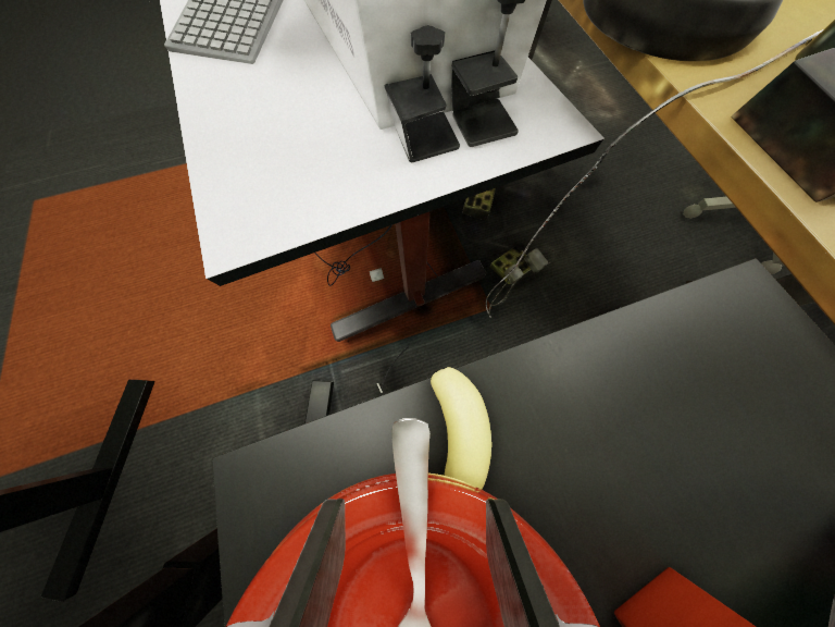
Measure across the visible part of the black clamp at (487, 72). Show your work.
Actual size: about 9.1 cm
Opposite edges: (452, 71), (516, 74)
Apparent size = sqrt((516 - 452)^2 + (74 - 71)^2) = 64 px
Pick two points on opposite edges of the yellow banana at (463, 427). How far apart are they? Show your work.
Actual size: about 2.8 cm
Opposite edges: (446, 430), (489, 424)
Apparent size = sqrt((489 - 446)^2 + (430 - 424)^2) = 43 px
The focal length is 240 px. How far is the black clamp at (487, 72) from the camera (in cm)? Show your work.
Depth = focal length * actual size / apparent size = 240 * 9.1 / 64 = 34.1 cm
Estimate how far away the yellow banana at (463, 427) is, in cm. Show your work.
Depth = focal length * actual size / apparent size = 240 * 2.8 / 43 = 15.6 cm
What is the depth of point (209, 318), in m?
0.978
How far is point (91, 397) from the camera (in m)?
0.885
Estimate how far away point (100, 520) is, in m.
0.759
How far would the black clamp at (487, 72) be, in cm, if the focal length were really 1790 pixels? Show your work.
Depth = focal length * actual size / apparent size = 1790 * 9.1 / 64 = 254.5 cm
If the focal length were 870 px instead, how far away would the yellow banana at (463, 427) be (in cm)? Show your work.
Depth = focal length * actual size / apparent size = 870 * 2.8 / 43 = 56.7 cm
